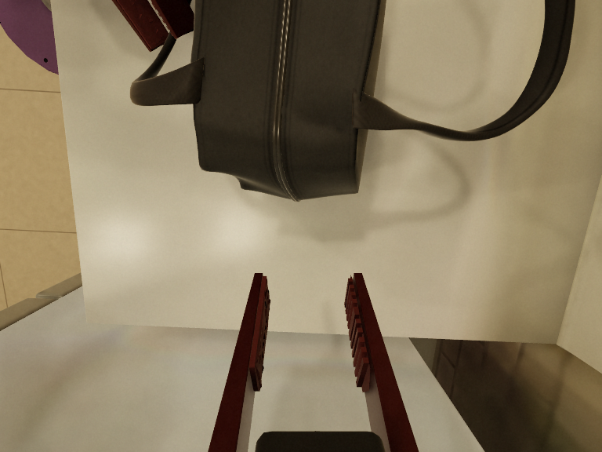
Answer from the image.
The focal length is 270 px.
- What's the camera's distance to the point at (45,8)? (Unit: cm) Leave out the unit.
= 80.1
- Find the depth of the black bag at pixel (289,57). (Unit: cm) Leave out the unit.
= 13.8
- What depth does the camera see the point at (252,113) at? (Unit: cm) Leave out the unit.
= 14.4
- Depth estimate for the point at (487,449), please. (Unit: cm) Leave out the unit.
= 50.4
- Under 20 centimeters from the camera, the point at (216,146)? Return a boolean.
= True
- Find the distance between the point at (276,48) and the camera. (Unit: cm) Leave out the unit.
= 13.7
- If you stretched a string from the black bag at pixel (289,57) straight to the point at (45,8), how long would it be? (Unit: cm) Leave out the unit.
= 114.4
